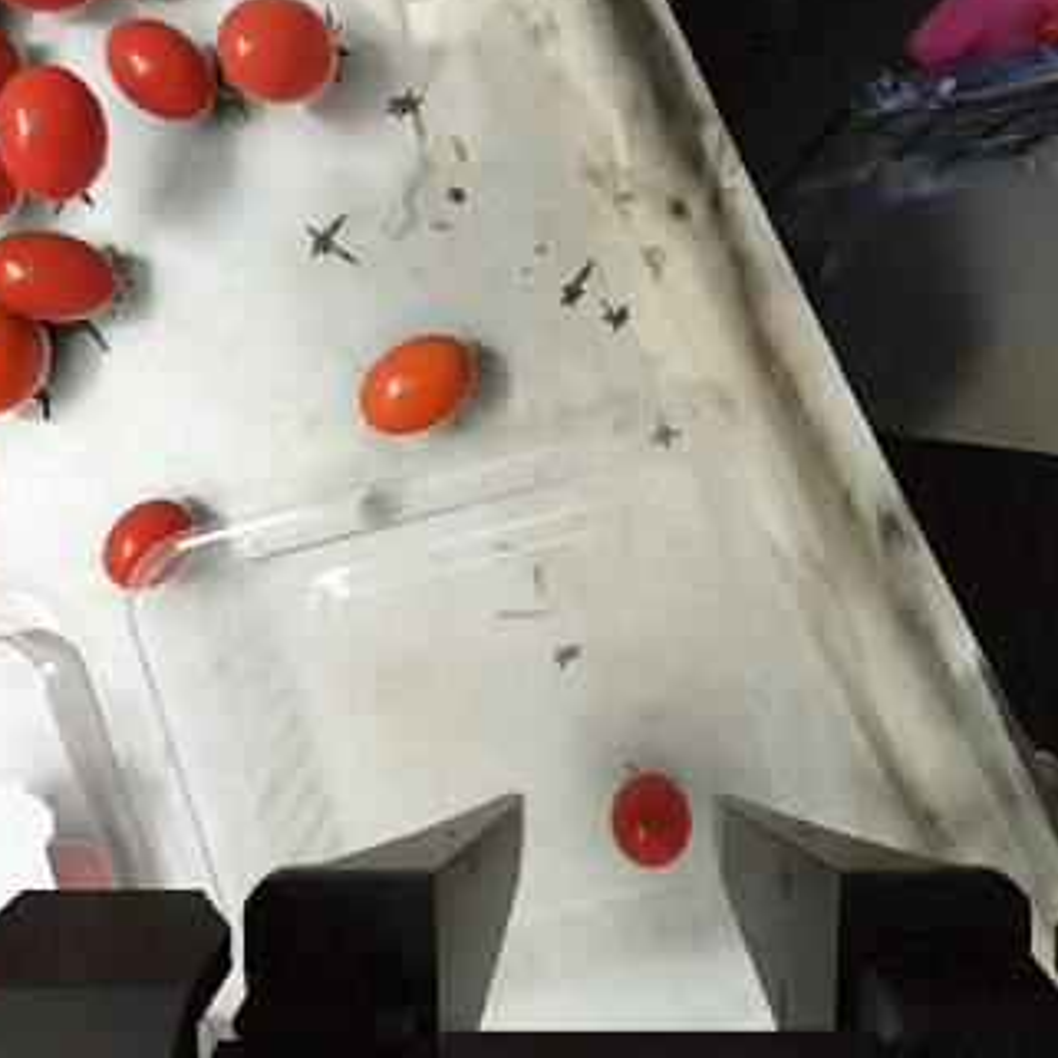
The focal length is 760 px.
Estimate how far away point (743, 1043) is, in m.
0.085
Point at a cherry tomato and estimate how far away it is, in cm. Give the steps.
Pixel: (410, 403)
Edges: (373, 427), (461, 339)
Apparent size = √((461 − 373)² + (427 − 339)²) = 124 px
True size ≈ 3.5 cm
Depth = focal length × true size / apparent size = 760 × 3.5 / 124 = 21.5 cm
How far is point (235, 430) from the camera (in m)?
0.236
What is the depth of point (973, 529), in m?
0.530
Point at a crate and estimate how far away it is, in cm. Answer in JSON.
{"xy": [931, 117], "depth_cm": 76.9}
